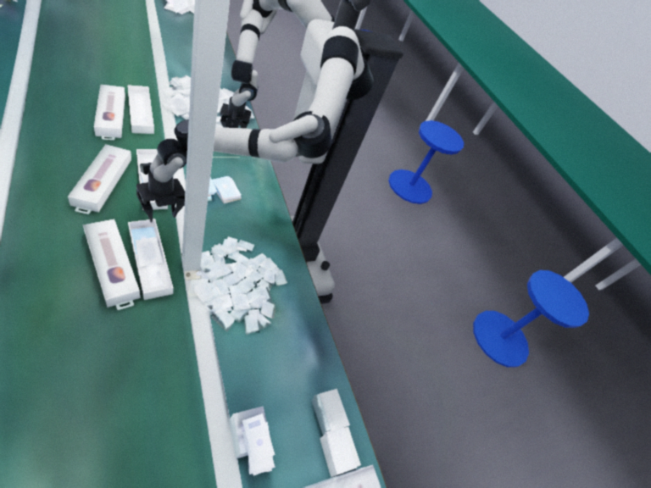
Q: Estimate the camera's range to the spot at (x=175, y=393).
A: ~868 mm
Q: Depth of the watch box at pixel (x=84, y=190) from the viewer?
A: ~1082 mm
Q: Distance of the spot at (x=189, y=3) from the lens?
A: ~1959 mm
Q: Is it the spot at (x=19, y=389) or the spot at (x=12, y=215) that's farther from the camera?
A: the spot at (x=12, y=215)
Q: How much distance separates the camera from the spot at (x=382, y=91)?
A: ~1247 mm
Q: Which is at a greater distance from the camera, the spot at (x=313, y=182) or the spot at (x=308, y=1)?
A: the spot at (x=313, y=182)
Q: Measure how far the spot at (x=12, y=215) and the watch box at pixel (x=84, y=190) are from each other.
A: ~177 mm
